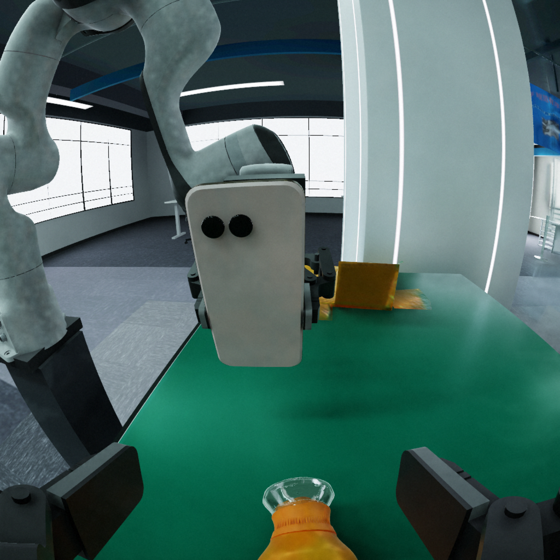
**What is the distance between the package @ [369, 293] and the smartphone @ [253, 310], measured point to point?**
46 centimetres

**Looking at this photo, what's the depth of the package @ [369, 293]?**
61 centimetres

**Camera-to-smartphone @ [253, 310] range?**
21 centimetres

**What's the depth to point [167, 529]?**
18 centimetres

